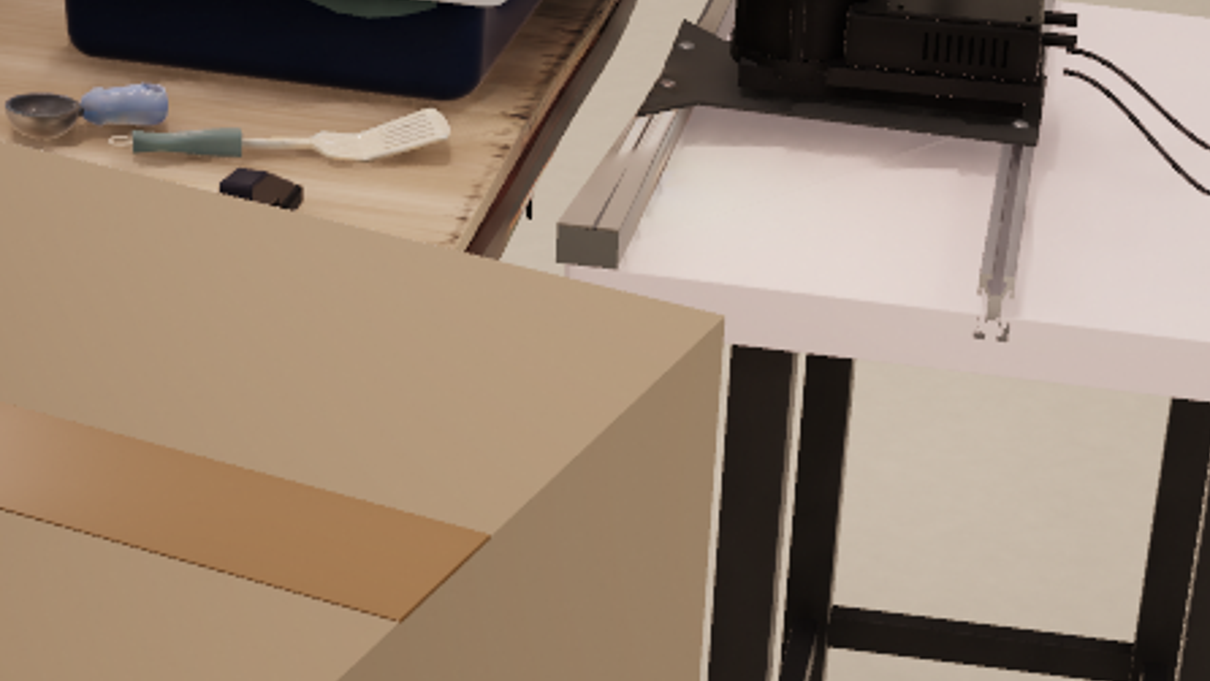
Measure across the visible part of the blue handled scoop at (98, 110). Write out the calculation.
Real size ≈ 8.6 cm
Edges: (8, 118), (167, 105)
Apparent size = √((167 - 8)² + (118 - 105)²) = 160 px
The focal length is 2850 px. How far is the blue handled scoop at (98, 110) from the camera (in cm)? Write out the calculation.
Distance from the camera = focal length × real size / apparent size = 2850 × 8.6 / 160 = 153.2 cm
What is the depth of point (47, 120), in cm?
153.9
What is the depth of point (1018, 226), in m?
1.629
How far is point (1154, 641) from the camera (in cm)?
225.0
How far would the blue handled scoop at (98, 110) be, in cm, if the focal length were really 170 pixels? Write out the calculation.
Distance from the camera = focal length × real size / apparent size = 170 × 8.6 / 160 = 9.1 cm
